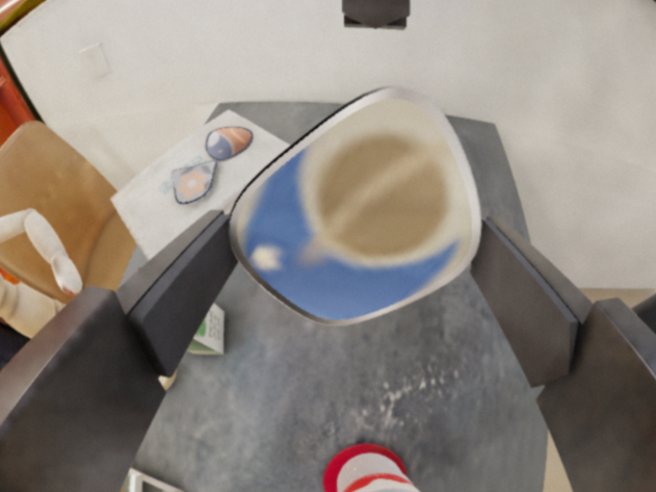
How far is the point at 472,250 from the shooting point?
0.072 m

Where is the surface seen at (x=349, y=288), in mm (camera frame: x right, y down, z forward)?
(6, 11, 80)

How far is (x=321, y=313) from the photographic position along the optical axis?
8.5cm

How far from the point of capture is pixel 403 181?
0.064m

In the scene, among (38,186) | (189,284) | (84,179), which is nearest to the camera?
(189,284)

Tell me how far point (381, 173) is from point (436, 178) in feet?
0.042

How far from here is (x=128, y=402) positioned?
36 millimetres

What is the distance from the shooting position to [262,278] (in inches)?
3.13

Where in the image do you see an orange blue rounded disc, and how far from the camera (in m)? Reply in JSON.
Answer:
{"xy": [227, 139], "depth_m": 0.380}

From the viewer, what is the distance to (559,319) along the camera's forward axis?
1.44 inches

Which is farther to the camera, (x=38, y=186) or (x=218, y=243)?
(x=38, y=186)

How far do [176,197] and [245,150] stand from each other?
0.110 m

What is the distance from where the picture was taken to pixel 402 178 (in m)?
0.064

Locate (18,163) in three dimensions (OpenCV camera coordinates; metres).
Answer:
(-0.830, -0.197, 0.475)

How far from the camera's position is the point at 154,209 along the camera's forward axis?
333 mm

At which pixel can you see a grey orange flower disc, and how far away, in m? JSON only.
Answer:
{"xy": [191, 186], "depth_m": 0.340}

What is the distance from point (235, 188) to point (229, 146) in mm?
76

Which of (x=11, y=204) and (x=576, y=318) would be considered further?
(x=11, y=204)

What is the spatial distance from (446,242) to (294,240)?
0.038 metres
